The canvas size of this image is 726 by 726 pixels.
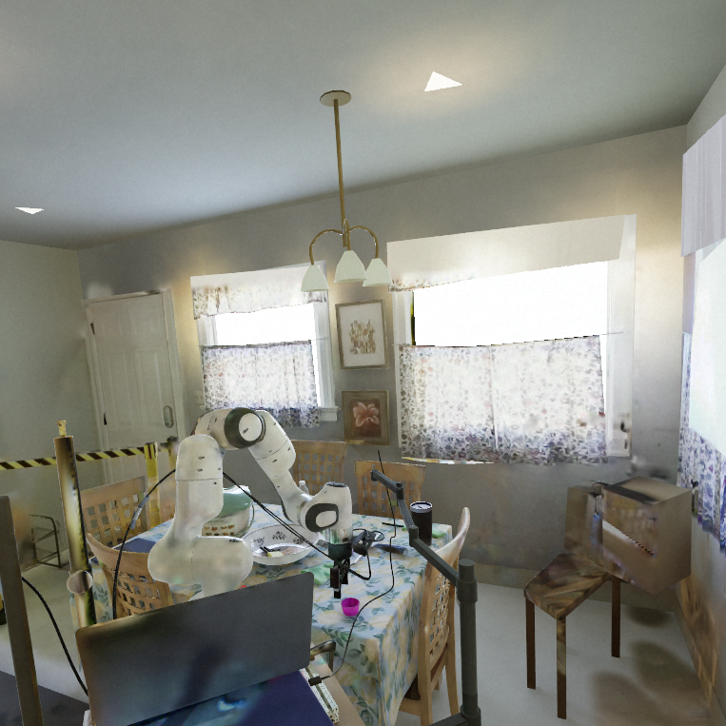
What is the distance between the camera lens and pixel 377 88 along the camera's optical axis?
6.211ft

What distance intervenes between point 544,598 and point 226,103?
2347 millimetres

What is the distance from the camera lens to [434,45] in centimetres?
165.2

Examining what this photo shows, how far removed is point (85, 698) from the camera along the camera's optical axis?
2.12m

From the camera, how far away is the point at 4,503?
2.426 ft

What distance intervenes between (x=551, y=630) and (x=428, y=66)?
269.1 centimetres

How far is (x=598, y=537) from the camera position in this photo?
7.315ft

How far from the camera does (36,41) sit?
4.599 feet

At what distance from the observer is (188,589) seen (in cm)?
166.1

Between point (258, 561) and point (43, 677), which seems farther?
point (43, 677)

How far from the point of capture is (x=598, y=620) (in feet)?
8.67

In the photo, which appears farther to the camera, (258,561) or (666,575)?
(666,575)

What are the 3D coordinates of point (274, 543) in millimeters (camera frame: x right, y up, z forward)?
(-386, -780, 1995)

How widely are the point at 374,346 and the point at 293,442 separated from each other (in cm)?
83.3

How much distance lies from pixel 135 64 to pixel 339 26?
652 millimetres

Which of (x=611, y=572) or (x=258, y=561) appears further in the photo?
(x=611, y=572)

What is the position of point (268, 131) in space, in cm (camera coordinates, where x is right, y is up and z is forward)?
(-42.1, 98.6, 216.3)
